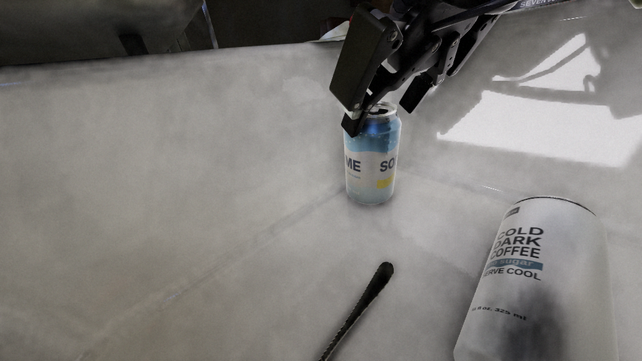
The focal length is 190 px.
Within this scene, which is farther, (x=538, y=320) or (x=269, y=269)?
(x=269, y=269)

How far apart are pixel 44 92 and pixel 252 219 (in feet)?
0.541

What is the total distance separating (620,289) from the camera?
0.147 m

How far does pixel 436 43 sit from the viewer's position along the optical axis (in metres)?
0.134

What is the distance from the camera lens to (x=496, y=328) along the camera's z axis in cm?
10.1

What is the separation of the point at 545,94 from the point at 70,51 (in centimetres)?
46.5

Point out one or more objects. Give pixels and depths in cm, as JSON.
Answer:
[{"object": "metal utensil", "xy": [386, 271], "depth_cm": 18.4}]

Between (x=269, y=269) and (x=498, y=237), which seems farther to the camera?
(x=269, y=269)

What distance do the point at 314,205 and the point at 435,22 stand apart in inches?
8.59

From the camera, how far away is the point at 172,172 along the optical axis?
157mm

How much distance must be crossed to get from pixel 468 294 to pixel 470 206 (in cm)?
11.7

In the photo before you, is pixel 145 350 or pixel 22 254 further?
pixel 145 350

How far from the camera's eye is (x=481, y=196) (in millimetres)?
247

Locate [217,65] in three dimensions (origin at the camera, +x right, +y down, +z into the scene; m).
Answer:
(-0.082, -0.090, 0.153)

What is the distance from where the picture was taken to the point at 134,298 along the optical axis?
16.9cm

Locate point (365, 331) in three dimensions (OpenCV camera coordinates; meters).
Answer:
(0.034, 0.116, 0.149)

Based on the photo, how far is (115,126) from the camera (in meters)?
0.128

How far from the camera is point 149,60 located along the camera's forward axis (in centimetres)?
13.1
